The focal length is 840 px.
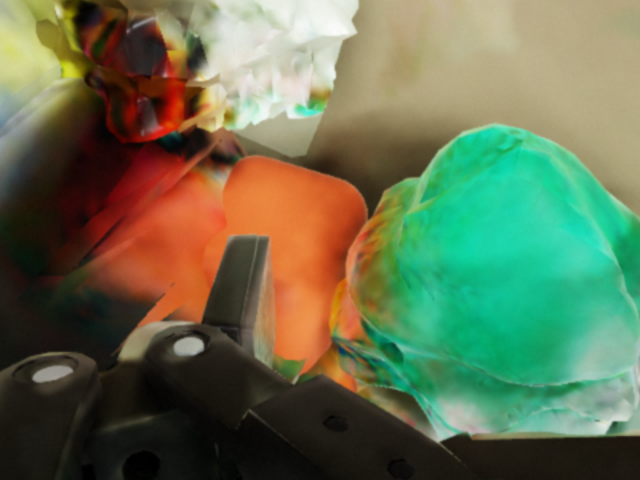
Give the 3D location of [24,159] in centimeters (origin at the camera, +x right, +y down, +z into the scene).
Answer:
(-5.5, -1.5, 15.6)

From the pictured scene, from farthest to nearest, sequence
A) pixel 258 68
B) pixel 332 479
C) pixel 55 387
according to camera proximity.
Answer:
1. pixel 258 68
2. pixel 55 387
3. pixel 332 479

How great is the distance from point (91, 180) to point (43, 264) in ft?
0.065

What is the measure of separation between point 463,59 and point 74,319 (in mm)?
94

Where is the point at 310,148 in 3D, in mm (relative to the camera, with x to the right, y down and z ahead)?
(-2, -22, 204)

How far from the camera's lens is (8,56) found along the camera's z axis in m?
0.158

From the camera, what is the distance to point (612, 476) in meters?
0.091

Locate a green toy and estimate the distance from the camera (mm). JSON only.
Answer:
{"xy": [487, 280], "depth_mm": 149}

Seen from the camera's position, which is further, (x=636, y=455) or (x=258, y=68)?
(x=258, y=68)

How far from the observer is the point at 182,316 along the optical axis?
17.0 cm

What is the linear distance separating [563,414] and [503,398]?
19 mm

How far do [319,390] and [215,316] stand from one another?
0.030 meters

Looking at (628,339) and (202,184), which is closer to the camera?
(628,339)

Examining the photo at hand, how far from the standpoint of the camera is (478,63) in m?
0.174

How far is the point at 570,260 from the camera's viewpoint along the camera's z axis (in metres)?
0.146

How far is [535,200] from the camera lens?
144 mm

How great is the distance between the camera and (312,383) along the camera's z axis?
0.325 ft

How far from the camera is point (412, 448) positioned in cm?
8.8
